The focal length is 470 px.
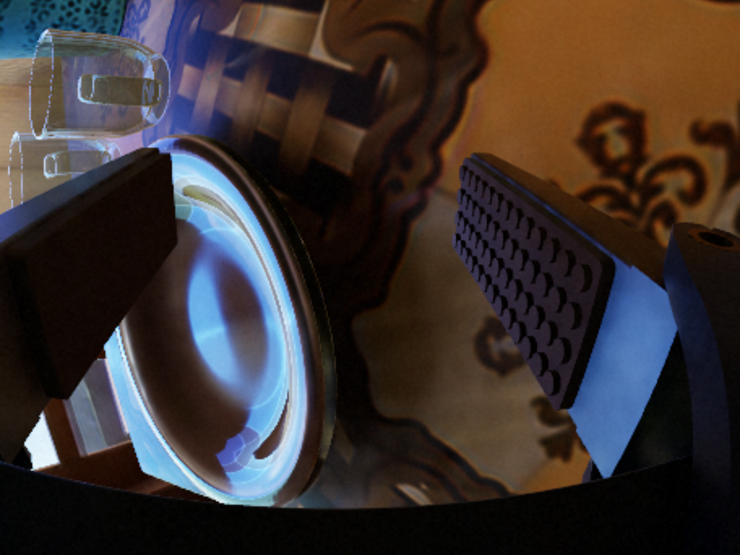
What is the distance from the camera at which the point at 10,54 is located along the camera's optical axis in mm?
278

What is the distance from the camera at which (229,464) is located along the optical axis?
0.253 meters

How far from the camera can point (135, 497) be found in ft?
0.056

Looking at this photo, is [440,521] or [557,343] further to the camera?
[557,343]

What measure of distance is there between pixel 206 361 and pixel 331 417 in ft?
0.441

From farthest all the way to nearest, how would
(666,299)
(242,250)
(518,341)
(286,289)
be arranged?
(242,250) > (286,289) > (518,341) > (666,299)

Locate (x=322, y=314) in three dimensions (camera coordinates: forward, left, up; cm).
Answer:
(18.3, 1.9, -1.4)

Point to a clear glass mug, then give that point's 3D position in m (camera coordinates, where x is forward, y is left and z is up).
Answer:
(132, 81), at (0.231, 0.138, 0.112)

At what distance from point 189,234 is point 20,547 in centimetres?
28.2

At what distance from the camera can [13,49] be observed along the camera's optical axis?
0.897 feet

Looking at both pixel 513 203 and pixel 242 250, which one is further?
pixel 242 250

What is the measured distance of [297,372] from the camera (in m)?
0.189

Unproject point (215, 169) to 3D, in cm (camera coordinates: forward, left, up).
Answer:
(20.2, 7.0, 4.9)

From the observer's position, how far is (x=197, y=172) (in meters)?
0.214

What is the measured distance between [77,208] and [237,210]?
149 mm

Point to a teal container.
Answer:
[81,5]

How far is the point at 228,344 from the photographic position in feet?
0.887

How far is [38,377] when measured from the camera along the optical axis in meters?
0.045

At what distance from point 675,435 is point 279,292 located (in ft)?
0.534
